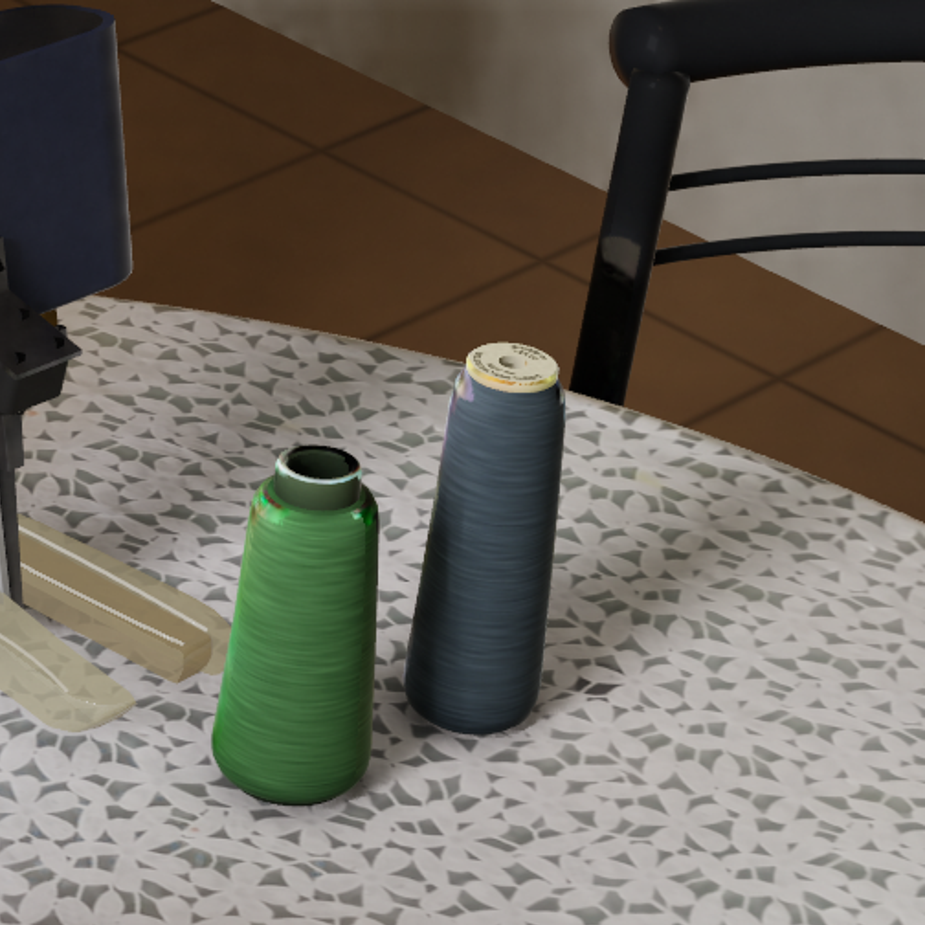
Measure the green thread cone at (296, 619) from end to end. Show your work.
Actual size ≈ 11.3 cm
Edge pixels: (289, 805), (303, 446)
Apparent size = √((303 - 289)² + (805 - 446)²) = 359 px
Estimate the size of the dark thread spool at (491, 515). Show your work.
Actual size ≈ 12.7 cm
Edge pixels: (465, 733), (513, 343)
Apparent size = √((513 - 465)² + (733 - 343)²) = 393 px
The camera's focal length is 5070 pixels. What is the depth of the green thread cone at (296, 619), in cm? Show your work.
Depth = focal length · actual size / apparent size = 5070 · 11.3 / 359 = 159.6 cm
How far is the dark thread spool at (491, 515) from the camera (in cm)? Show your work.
Depth = focal length · actual size / apparent size = 5070 · 12.7 / 393 = 163.8 cm
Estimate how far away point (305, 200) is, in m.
3.537
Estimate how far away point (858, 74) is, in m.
3.401
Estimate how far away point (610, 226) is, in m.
1.885
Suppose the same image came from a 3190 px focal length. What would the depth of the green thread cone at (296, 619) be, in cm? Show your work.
Depth = focal length · actual size / apparent size = 3190 · 11.3 / 359 = 100.4 cm
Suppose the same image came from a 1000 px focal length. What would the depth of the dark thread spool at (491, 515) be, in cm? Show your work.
Depth = focal length · actual size / apparent size = 1000 · 12.7 / 393 = 32.3 cm
